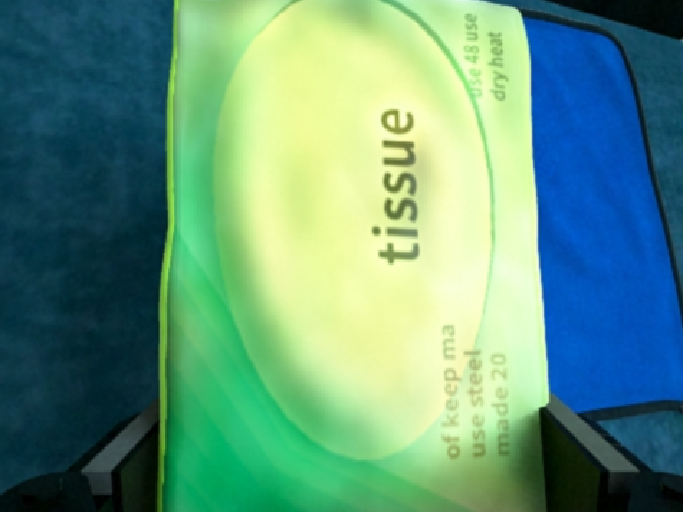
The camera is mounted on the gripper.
- straight-line distance pixel (449, 193) to the green tissue pack at (394, 294) (centimeters): 3
- depth reading for the green tissue pack at (394, 294) (centimeters): 10
- closer to viewer pixel (449, 193) vs pixel (108, 209): pixel (449, 193)
- pixel (657, 271) z-depth (centimeters): 33
